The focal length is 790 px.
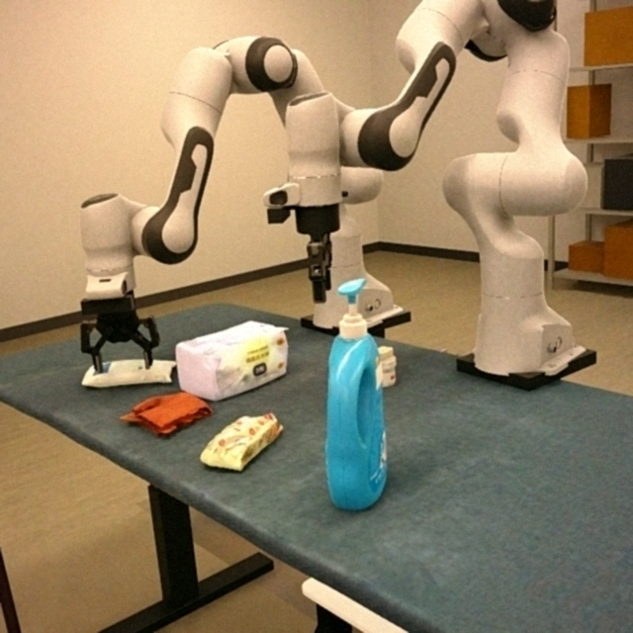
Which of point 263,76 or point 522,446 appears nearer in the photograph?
point 522,446

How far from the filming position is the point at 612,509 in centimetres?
98.1

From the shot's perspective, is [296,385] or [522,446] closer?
[522,446]

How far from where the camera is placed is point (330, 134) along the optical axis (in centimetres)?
126.3

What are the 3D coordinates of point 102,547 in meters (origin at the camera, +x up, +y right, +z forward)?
(-0.704, -0.653, 2.398)

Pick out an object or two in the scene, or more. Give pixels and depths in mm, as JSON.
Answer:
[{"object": "large plastic pack", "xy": [233, 372], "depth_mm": 1445}, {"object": "white packet", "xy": [124, 377], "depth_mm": 1557}, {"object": "blue pump bottle", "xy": [346, 469], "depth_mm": 998}, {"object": "folded cloth", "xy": [165, 420], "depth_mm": 1300}]

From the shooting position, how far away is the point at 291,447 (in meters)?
1.226

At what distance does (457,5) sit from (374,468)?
0.831m

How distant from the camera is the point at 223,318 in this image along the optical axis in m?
2.020

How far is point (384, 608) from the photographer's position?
84.2cm

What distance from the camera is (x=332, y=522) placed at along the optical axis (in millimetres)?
997

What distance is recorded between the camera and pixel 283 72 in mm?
1507

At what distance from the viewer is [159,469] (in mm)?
1183

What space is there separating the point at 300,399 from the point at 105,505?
148.9 centimetres

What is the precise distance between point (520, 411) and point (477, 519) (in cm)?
36.2

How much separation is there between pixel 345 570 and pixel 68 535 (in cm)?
182.9

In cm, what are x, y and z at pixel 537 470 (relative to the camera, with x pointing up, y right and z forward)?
(-21.5, 30.8, 109.7)

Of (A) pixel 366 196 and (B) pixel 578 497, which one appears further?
(A) pixel 366 196
